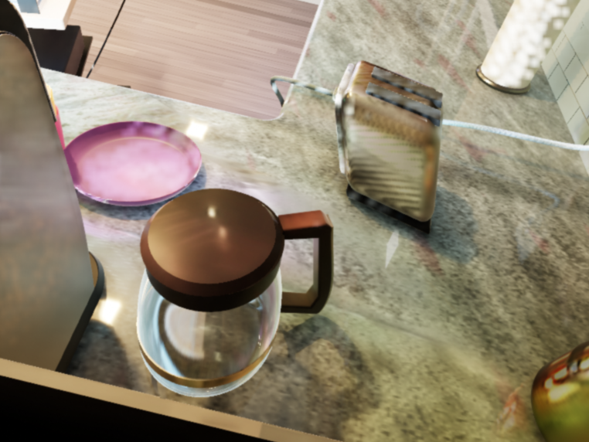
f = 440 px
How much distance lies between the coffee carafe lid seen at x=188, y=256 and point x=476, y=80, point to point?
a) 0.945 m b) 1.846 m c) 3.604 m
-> a)
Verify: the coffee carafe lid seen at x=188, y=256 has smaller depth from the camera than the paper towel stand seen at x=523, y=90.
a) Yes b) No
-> a)
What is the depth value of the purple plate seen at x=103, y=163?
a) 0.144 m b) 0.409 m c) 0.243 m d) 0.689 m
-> d)
